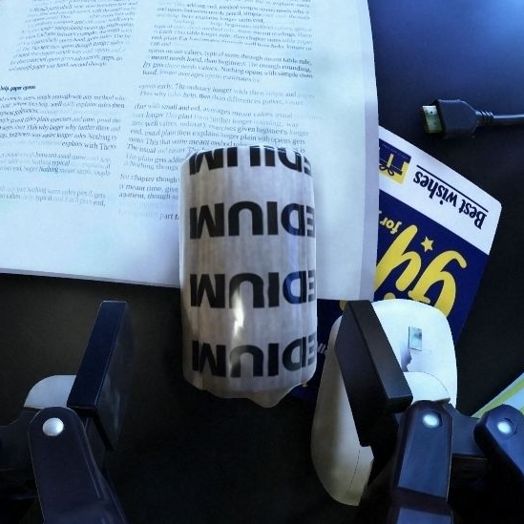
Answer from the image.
Input: How far off is the black monitor cable near x=454, y=123 from the hand's fingertips?
a) 137 cm
b) 15 cm
c) 65 cm
d) 31 cm
Output: b)
Input: Tell me which is closer to the gripper: the spot at x=12, y=163 or the spot at x=199, y=399.
a) the spot at x=12, y=163
b) the spot at x=199, y=399
Output: b)
Input: What's the left-right and up-down distance between where the gripper is pointing and the spot at x=225, y=186?
a) left: 0 cm and down: 3 cm
b) left: 0 cm and up: 3 cm
Output: b)
Input: How much more forward travel do the fingers need to be level with the spot at x=225, y=186? No need to be exact.
Output: 2 cm.
